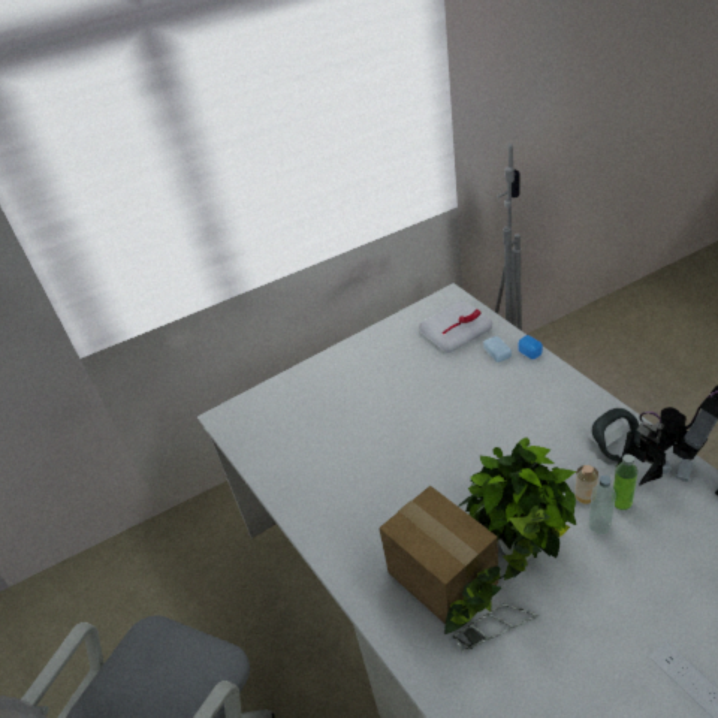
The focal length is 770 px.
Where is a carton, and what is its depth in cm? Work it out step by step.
Position in the image: (431, 537)
Edges: (396, 513), (472, 581)
Size in the image = √((472 - 396)² + (581 - 513)²) = 102 px
Actual size ≈ 27.6 cm
Depth = focal length × actual size / size in the image = 770 × 27.6 / 102 = 208.4 cm
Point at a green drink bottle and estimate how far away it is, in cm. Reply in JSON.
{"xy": [621, 489], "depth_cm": 229.0}
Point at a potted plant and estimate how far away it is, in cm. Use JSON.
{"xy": [518, 501], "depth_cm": 205.3}
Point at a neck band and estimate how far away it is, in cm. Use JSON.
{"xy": [602, 434], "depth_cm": 246.5}
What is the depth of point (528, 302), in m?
4.014
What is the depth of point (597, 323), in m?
4.164
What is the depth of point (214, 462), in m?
3.453
